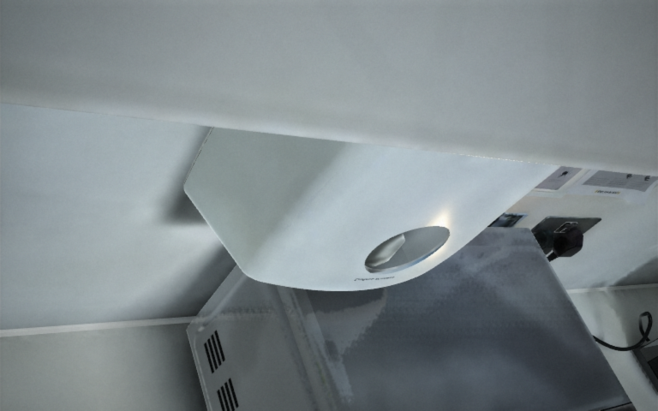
Query: Say the depth of the socket near (553, 221). Reply in plain English.
Result: That's 1.03 m.
Query: Is pixel (217, 280) more in the foreground than the power cord near (604, 343)?
Result: yes
Query: What is the Euclidean distance between the power cord near (604, 343) and the socket near (553, 221)? Reply in plain English.
Result: It's about 0.42 m.
